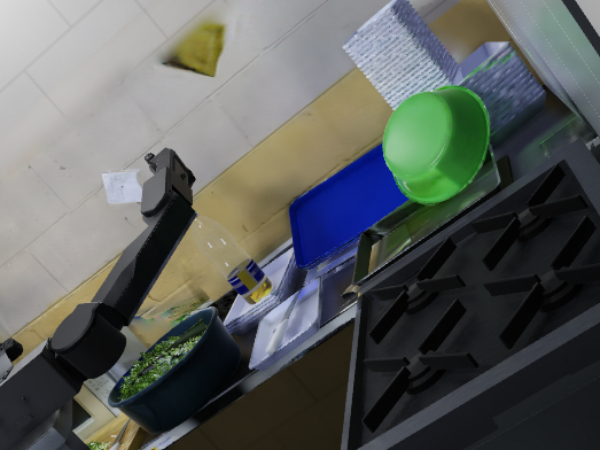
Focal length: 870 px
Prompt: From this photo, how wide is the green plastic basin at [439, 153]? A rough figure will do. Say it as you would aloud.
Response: Twenty-eight centimetres.

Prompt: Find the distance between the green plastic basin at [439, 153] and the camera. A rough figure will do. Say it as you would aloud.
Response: Two hundred twelve centimetres.

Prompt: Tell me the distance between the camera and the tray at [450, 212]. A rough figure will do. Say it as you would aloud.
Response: Two hundred twelve centimetres.

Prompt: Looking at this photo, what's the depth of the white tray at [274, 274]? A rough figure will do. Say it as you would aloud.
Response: Two hundred sixty-nine centimetres.

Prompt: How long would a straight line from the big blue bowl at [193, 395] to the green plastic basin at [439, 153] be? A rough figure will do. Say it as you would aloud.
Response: Eighty-six centimetres.

